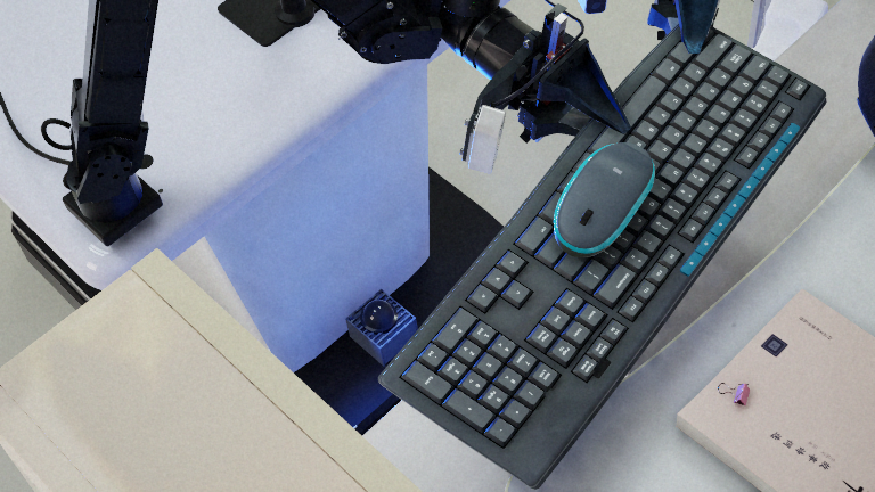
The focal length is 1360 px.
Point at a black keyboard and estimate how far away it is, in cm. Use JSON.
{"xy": [734, 130], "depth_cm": 114.0}
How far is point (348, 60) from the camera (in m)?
1.40
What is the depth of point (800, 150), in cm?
129.2
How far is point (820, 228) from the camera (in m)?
1.17
